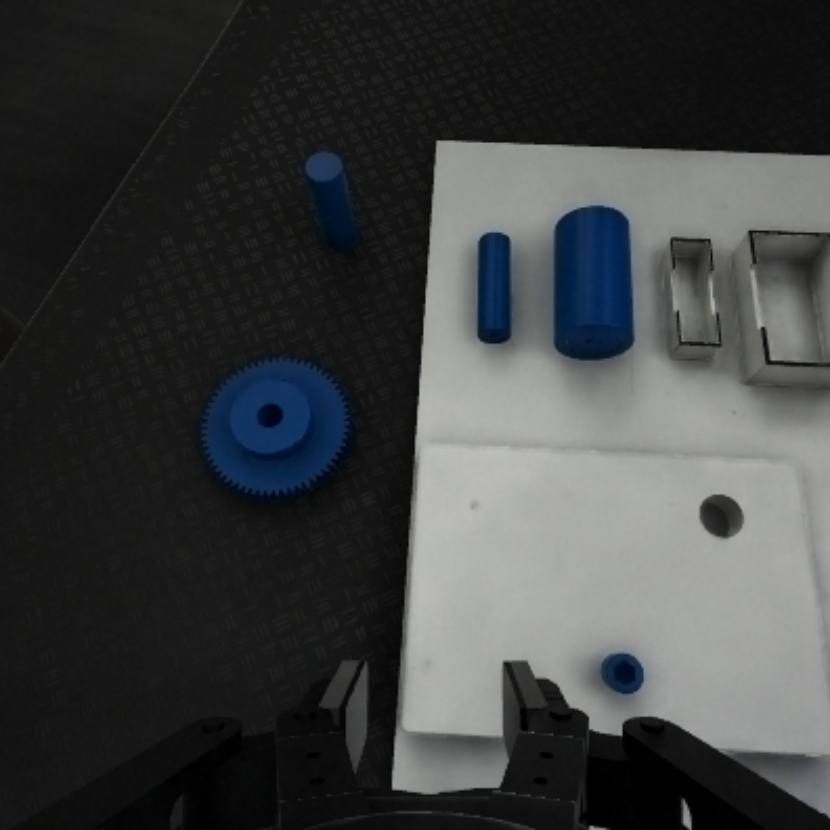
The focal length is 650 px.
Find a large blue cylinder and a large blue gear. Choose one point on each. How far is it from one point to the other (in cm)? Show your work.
Large blue cylinder: at (608, 302), depth ≈ 26.1 cm
Large blue gear: at (271, 466), depth ≈ 26.8 cm
Difference across the image ≈ 15.3 cm
Depth difference = 26.8 - 26.1 = 0.7 cm
Straight-line distance = √(difference across the image² + depth difference²) = √(15.3² + 0.7²) = 15.3 cm
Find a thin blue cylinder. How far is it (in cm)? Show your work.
Location: (495, 286)
Edges: (494, 233), (494, 343)
Apparent size = 343 - 233 = 110 px
Actual size ≈ 5.1 cm
Depth = focal length · actual size / apparent size = 650 · 5.1 / 110 = 30.1 cm
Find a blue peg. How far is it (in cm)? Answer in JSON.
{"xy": [332, 195], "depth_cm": 27.7}
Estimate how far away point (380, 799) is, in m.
0.109
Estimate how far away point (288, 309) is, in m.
0.305
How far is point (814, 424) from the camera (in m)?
0.278
